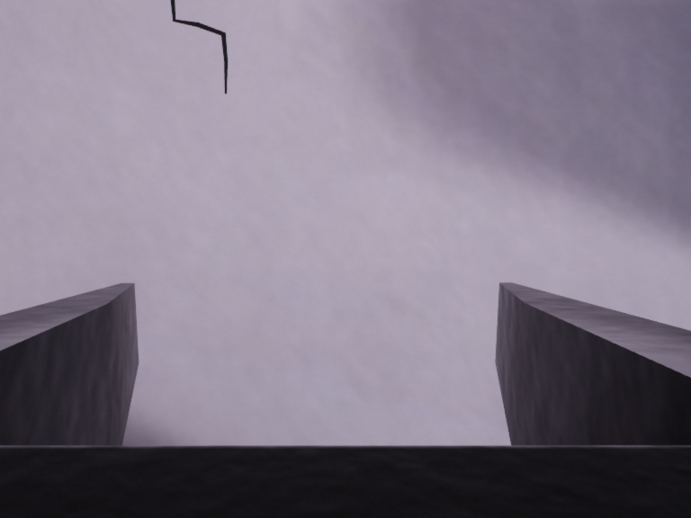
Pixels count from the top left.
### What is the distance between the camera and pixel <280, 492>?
About 1.9cm.

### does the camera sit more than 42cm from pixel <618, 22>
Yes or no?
No.

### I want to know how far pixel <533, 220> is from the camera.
About 25.4cm.

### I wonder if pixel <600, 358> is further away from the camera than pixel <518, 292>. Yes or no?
No.

